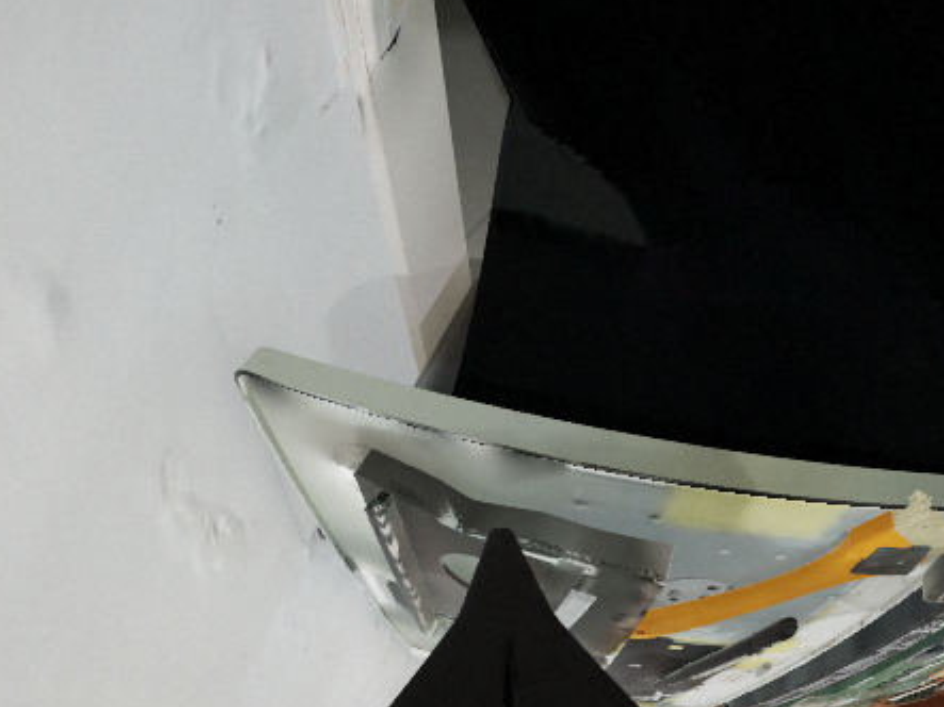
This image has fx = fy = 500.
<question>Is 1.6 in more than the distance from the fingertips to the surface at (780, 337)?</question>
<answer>no</answer>
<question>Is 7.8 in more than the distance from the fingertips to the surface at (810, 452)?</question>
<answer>yes</answer>
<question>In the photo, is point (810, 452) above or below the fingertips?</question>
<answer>above</answer>
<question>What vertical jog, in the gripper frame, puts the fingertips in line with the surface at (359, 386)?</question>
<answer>up 0.8 in</answer>
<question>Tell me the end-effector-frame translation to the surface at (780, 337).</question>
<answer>right 3.0 in, up 1.4 in, forward 1.2 in</answer>
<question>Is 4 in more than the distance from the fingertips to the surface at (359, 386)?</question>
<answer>yes</answer>
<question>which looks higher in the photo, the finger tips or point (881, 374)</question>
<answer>point (881, 374)</answer>
